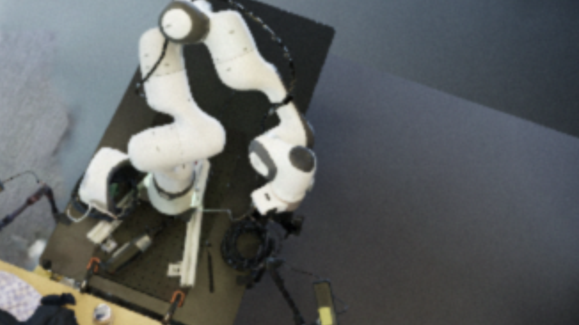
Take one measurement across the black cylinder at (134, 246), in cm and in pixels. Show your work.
Physical span ≈ 26.6 cm
Edge pixels: (103, 271), (174, 216)
Apparent span = √((174 - 103)² + (271 - 216)²) = 90 px
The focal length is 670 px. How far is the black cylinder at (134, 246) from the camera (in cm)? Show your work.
Distance = focal length × physical span / apparent span = 670 × 26.6 / 90 = 198.0 cm
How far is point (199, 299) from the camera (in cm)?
197.0
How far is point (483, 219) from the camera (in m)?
3.032
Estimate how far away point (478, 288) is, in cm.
288.2
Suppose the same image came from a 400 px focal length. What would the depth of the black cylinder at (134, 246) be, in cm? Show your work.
Distance = focal length × physical span / apparent span = 400 × 26.6 / 90 = 118.2 cm
